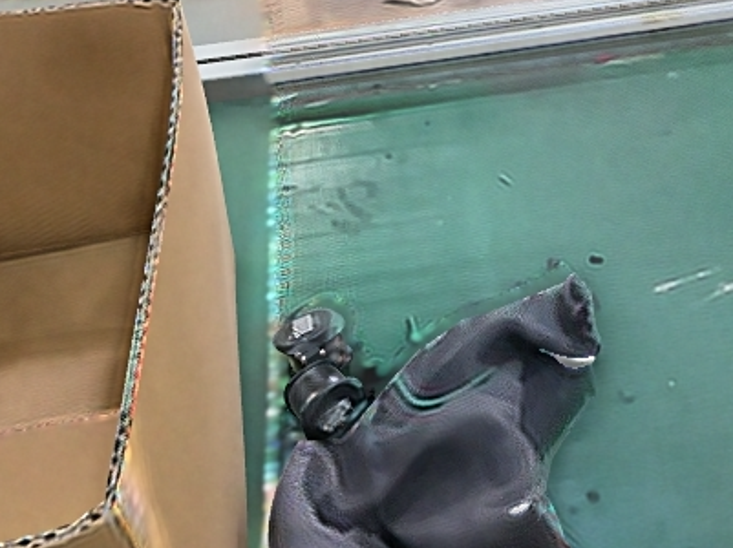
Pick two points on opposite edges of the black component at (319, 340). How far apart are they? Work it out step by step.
True span ≈ 3.1 cm
Endpoints: (279, 352), (341, 335)
Apparent span = √((341 - 279)² + (352 - 335)²) = 64 px
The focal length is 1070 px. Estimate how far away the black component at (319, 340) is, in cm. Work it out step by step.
Distance from the camera = focal length · true span / apparent span = 1070 · 3.1 / 64 = 51.8 cm
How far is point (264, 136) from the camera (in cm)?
69.2
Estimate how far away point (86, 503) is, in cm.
47.1
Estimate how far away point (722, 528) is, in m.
0.47
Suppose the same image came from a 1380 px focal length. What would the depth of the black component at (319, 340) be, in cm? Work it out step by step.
Distance from the camera = focal length · true span / apparent span = 1380 · 3.1 / 64 = 66.8 cm
